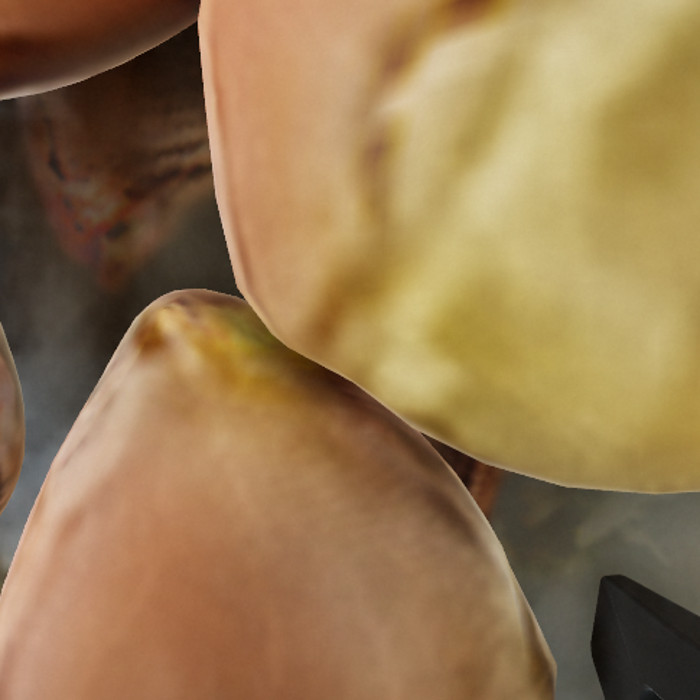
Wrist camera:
Q: depth from camera for pixel (617, 528)
Answer in cm. A rough figure will do.
A: Around 14 cm.
Q: Pick the nearer of pixel (227, 569) and pixel (671, 530).
A: Pixel (227, 569).
Q: Who is nearer to the camera, pixel (80, 511) or pixel (94, 158)?
A: Pixel (80, 511).
Q: Straight-line distance, pixel (94, 158) to pixel (80, 511) in cm? A rough figure will do.
A: Around 8 cm.
Q: Camera-to-pixel (133, 446) range in cm? A rough figure will do.
A: Around 9 cm.
Q: How far away does pixel (197, 537) sit from the point where this was shot in cm? A rough figure will do.
A: Around 9 cm.
Q: How far apart, point to point, are pixel (617, 528) and pixel (671, 530) in cm? A rough figure will do.
A: Around 1 cm.
Q: How long would a straight line from pixel (133, 446) to pixel (227, 569) be in cm? A rough figure will do.
A: Around 2 cm.
